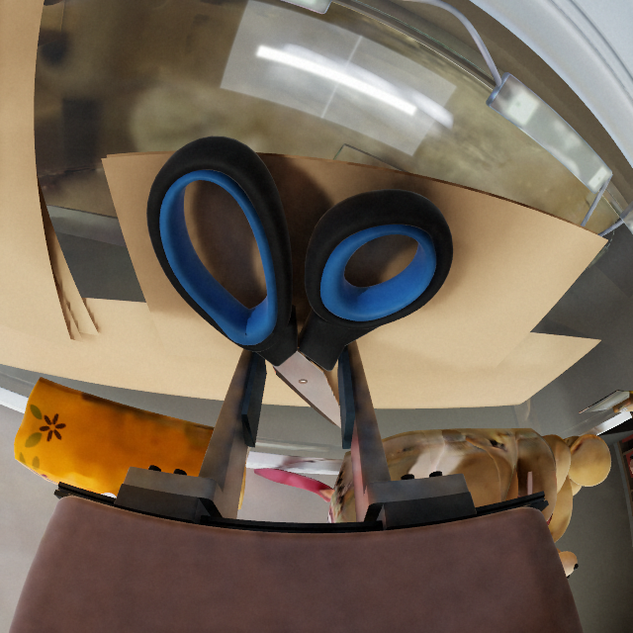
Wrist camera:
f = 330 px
1. the depth at the point at x=157, y=158? Answer in a sentence.
I'd say 7.6 cm.
2. Next: depth of the point at x=51, y=469 minus depth of the point at x=48, y=226. Tell me briefly.
Something like 8.4 cm.
3. Can you tell how far the point at x=414, y=245 is from the camera? Tell me briefly.
Estimated at 10.4 cm.
4. distance camera the point at x=193, y=299
Tell me briefly.
9.8 cm, roughly.
